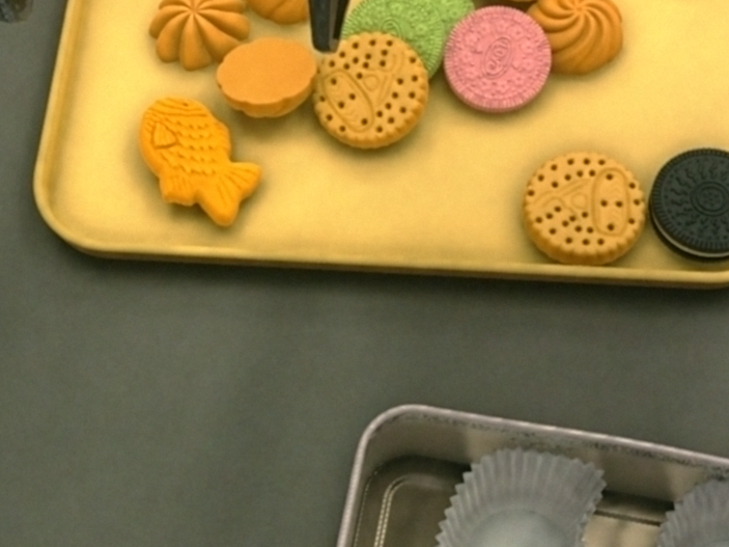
The z-distance from the camera to the pink round cookie at [491, 45] is 23.8 in.
The z-distance from the camera to the orange fish shaped cookie at [169, 129] is 23.1 in.
The z-distance from the camera to the orange scalloped cookie at [213, 23] is 24.3 in.
The z-distance from the camera to point [254, 426] is 21.8 in.
The z-distance from the camera to point [516, 204] is 23.1 in.
The z-distance from the camera to point [65, 416] is 22.0 in.
